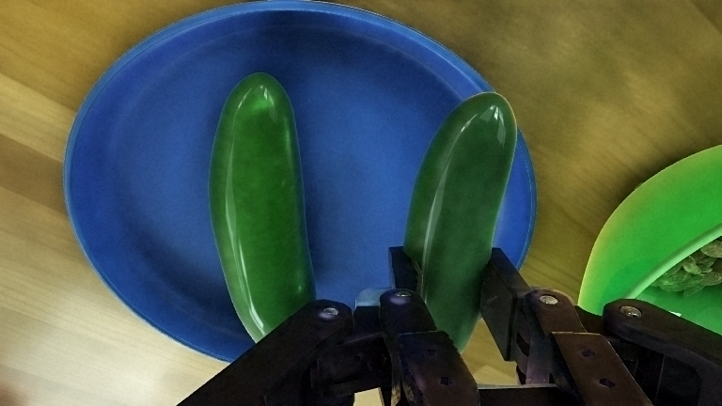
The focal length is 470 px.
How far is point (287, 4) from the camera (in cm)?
13.8
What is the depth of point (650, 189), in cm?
17.7
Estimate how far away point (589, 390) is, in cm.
8.3
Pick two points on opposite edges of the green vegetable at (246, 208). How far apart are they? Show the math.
True size ≈ 3.5 cm
Endpoints: (209, 213), (304, 201)
Size in pixels = sqrt((304 - 209)^2 + (213 - 201)^2) = 96 px
